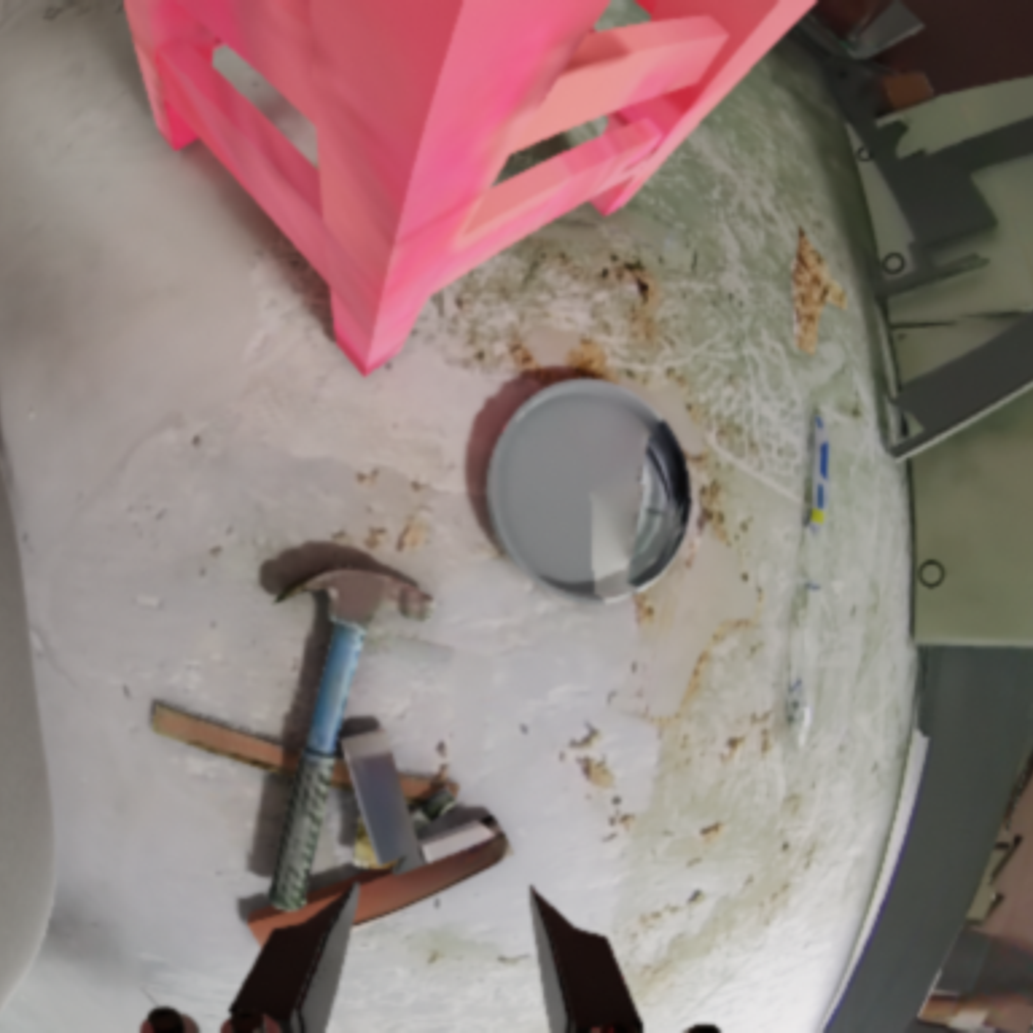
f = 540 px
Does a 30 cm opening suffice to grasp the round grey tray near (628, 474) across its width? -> Yes.
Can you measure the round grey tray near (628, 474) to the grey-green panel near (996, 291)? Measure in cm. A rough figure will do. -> 61 cm.
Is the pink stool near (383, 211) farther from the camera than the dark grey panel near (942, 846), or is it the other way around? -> The dark grey panel.
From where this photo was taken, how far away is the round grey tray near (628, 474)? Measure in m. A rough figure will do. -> 0.43 m.
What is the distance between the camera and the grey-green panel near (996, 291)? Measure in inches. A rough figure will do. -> 16 in.
